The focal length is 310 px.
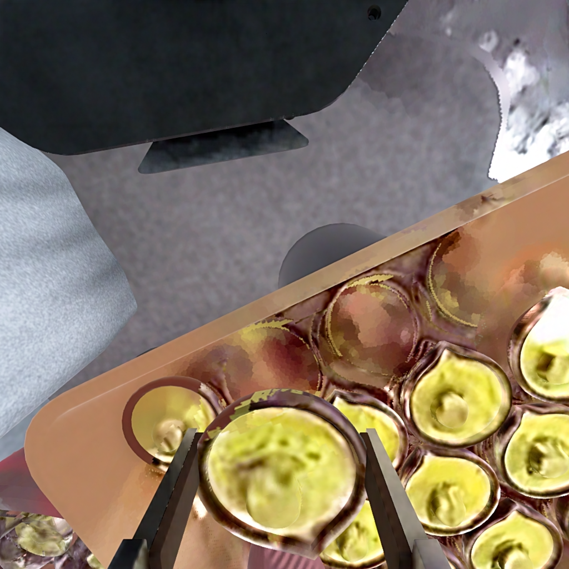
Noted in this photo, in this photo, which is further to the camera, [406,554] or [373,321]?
[373,321]

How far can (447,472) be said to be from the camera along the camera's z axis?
0.693ft

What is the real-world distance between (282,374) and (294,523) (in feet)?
0.332

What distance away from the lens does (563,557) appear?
0.777 feet

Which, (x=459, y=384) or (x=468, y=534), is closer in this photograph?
(x=459, y=384)

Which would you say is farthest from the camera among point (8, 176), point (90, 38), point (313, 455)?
point (8, 176)

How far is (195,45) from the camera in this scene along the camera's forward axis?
11.22 inches

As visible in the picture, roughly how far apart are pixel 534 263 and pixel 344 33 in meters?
0.256

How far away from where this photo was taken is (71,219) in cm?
57.0

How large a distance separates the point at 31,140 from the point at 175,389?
0.296 meters

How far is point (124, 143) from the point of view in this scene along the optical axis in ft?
1.002

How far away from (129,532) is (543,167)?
291mm

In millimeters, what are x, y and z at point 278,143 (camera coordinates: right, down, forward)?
(-9, -220, 479)

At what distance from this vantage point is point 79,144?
0.305 metres

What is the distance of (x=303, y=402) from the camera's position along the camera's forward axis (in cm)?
11.1

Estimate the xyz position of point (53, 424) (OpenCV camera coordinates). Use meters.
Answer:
(-0.120, 0.073, 0.159)

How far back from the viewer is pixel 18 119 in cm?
30.0
